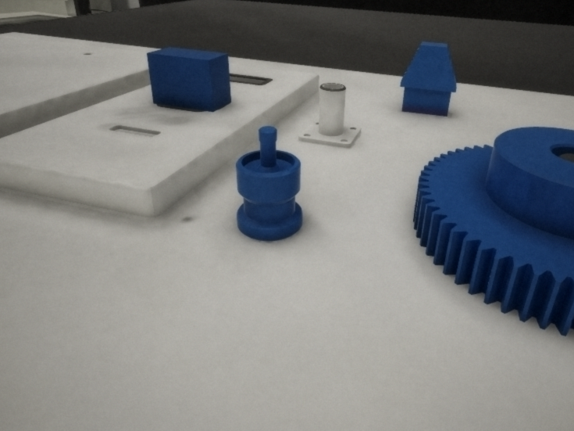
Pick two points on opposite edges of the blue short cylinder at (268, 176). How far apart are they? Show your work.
True size ≈ 2.3 cm
Edge pixels: (268, 126), (270, 240)
Size in the image = √((270 − 268)² + (240 − 126)²) = 114 px
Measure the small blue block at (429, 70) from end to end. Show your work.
True size ≈ 2.7 cm
Edge pixels: (425, 114), (433, 42)
Size in the image = √((433 − 425)² + (114 − 42)²) = 72 px
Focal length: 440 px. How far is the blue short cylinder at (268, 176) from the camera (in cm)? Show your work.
Distance from the camera = focal length × true size / size in the image = 440 × 2.3 / 114 = 8.9 cm
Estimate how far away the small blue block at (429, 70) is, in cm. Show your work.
Distance from the camera = focal length × true size / size in the image = 440 × 2.7 / 72 = 16.5 cm
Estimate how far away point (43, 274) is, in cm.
7.9
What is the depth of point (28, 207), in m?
0.098
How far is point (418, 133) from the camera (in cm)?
15.6
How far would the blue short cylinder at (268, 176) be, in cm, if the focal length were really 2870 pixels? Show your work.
Distance from the camera = focal length × true size / size in the image = 2870 × 2.3 / 114 = 57.9 cm
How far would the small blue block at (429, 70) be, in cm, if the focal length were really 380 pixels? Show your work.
Distance from the camera = focal length × true size / size in the image = 380 × 2.7 / 72 = 14.2 cm
